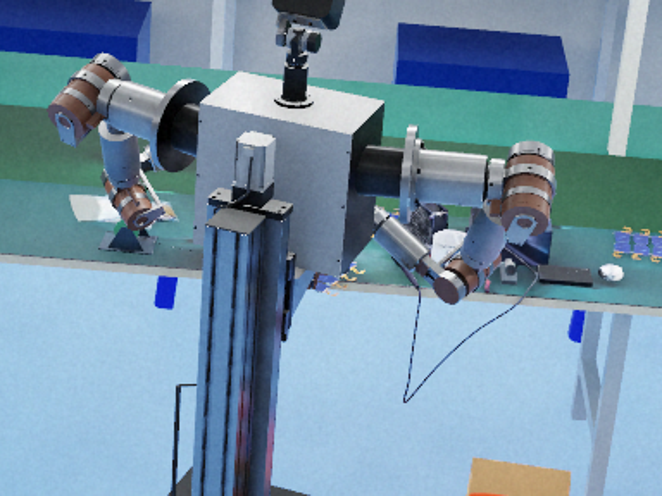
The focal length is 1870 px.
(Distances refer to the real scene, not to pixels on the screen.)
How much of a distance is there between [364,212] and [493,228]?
0.25 meters

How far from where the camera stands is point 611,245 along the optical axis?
13.790ft

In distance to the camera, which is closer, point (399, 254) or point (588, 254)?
point (399, 254)

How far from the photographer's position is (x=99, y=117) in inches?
137.03

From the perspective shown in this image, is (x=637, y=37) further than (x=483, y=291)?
Yes

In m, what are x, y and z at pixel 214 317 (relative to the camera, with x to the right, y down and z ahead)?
(-0.199, 0.120, 3.212)

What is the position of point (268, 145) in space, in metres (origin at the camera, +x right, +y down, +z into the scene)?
(-0.106, -0.173, 3.158)

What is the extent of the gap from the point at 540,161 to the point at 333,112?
373mm

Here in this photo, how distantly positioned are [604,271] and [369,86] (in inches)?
46.14

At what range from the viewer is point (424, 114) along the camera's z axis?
190.62 inches

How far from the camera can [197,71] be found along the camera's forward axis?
5.00 m

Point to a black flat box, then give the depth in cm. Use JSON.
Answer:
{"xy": [559, 276], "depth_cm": 401.6}

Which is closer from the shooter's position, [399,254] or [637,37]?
[399,254]

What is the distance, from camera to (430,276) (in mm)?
3595

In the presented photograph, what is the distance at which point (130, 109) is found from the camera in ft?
11.29

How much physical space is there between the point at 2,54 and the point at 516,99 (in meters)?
1.38

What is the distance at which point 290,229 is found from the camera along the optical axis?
3.32 meters

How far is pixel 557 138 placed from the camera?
15.619 feet
